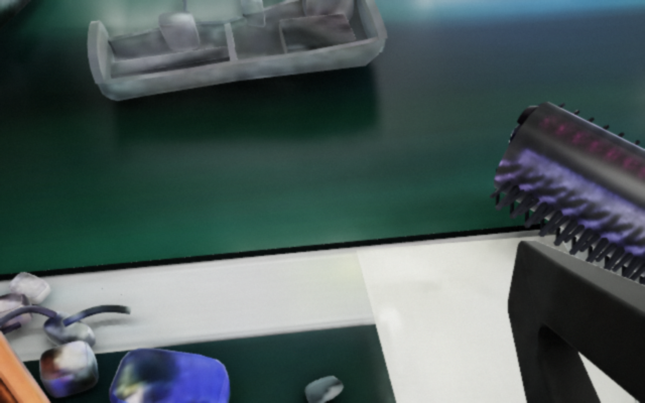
[request] Lateral offset, tool tip to the small grey scrap at pixel [317, 392] (cm)? No need to be exact. Format: JSON Positive means right.
[reply] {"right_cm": 1}
[request] How far must I push the gripper forward so the fingertips line up with the small grey scrap at pixel [317, 392] (cm)? No need to be exact. Format: JSON
[reply] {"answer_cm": 12}
[request] Which direction, left or right, aligns the end effector with point [447, 177]? Format: JSON
[reply] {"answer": "right"}
[request] Hey, is point [187, 294] within 10 cm of your fingertips right now? Format: JSON
[reply] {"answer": false}
[request] Along the tool's pointing axis, how far past the tip is point [447, 177] (cm)? No need to be exact. Format: JSON
[reply] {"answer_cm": 31}
